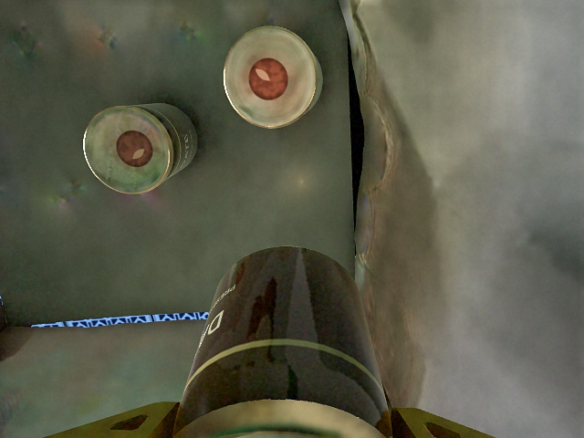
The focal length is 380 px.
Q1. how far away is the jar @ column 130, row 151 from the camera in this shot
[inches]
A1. 8.3

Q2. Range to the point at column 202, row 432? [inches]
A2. 2.5

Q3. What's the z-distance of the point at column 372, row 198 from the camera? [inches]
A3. 9.7

